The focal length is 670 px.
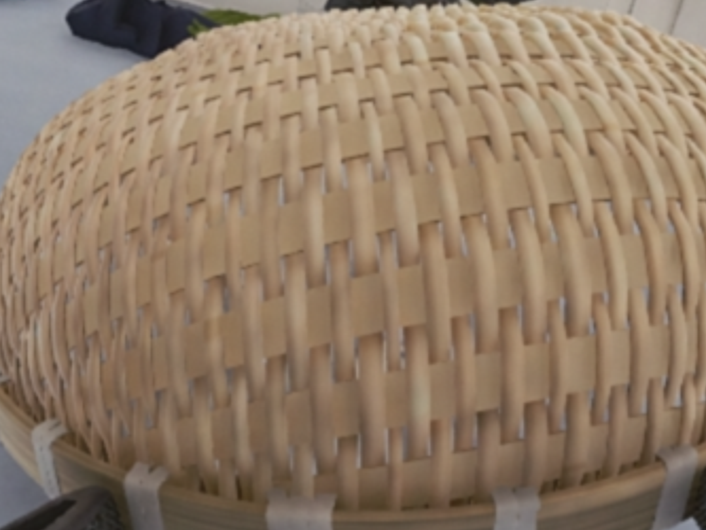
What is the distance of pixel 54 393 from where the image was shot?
4.40 inches

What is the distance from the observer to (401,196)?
0.093 metres

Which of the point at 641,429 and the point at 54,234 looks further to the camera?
the point at 54,234

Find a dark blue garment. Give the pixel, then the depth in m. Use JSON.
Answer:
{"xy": [113, 15], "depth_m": 0.620}

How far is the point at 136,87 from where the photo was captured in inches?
5.76

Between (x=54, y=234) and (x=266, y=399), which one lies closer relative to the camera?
(x=266, y=399)

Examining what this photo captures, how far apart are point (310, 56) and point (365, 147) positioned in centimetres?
4.2

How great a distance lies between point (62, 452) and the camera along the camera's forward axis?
105 mm

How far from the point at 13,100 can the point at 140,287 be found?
412 millimetres

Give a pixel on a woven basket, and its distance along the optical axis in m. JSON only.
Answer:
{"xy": [581, 121], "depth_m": 0.102}

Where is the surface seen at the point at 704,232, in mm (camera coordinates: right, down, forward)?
(54, -4, 93)

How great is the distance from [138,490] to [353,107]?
0.071 meters

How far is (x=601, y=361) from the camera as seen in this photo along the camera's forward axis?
8.7 centimetres

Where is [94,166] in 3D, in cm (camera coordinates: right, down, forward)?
(-4.9, -1.8, 11.9)

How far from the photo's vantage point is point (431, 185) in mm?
95

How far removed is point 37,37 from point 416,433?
26.84 inches

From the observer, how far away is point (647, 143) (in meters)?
0.100

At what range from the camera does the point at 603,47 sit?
0.414 feet

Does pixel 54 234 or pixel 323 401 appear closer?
pixel 323 401
